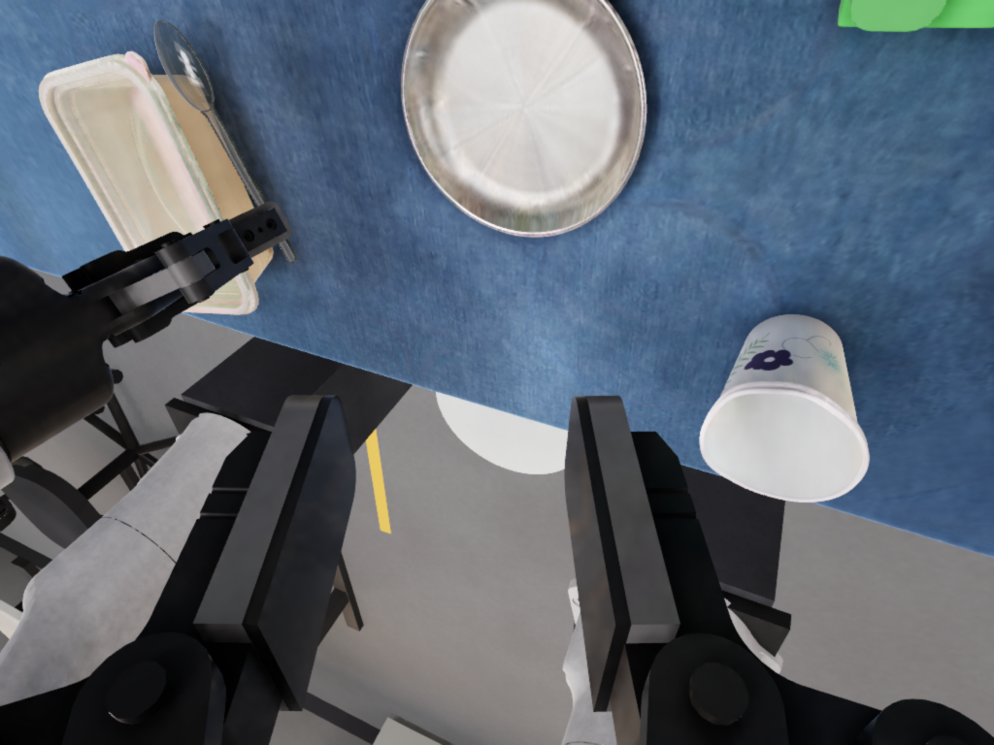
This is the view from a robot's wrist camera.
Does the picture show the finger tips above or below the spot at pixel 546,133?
below

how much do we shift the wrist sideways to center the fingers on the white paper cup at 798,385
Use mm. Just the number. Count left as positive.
-140

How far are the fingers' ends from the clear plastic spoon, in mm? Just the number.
321

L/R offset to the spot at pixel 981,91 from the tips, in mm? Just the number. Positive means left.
-203

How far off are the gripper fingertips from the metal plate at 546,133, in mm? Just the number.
282

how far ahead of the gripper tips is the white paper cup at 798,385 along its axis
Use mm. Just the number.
140

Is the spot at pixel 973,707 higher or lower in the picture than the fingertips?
lower

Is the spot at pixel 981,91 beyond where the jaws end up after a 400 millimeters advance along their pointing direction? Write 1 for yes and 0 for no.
0

